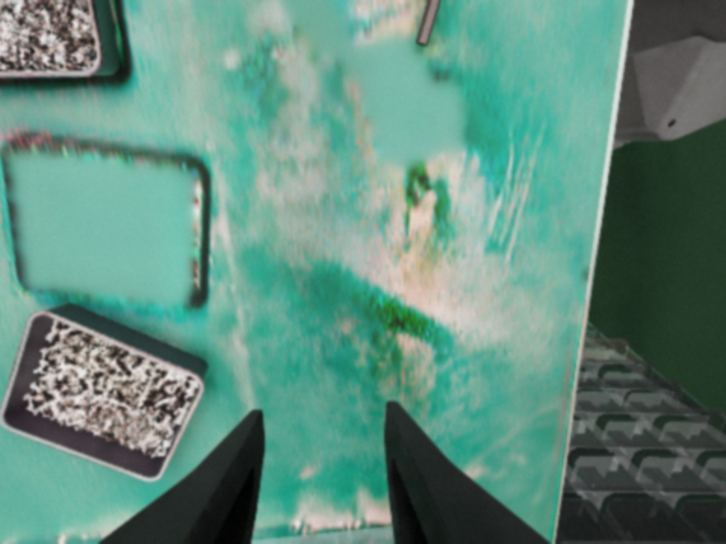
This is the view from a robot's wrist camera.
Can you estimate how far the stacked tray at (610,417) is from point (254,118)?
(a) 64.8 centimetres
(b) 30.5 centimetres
a
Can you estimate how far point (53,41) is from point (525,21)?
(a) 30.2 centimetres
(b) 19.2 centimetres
b
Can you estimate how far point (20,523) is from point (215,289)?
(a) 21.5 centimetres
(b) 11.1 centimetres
a
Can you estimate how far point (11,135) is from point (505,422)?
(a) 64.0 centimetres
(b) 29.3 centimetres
b
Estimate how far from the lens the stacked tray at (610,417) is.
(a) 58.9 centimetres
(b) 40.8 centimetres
a
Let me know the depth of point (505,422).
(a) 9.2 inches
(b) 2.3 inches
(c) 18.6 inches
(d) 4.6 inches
a
